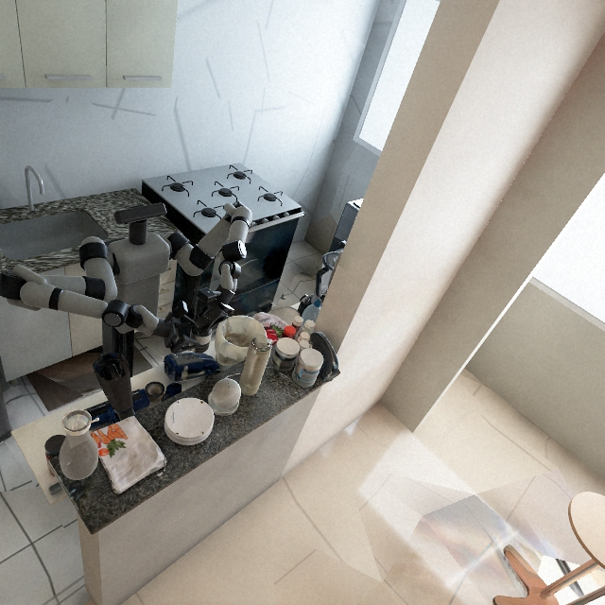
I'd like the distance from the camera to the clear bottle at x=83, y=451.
That's 1.21 m.
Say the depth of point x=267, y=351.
The depth is 1.51 m.
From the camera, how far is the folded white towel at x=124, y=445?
Estimated at 1.37 m.
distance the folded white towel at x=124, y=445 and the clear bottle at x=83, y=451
Roughly 0.18 m.
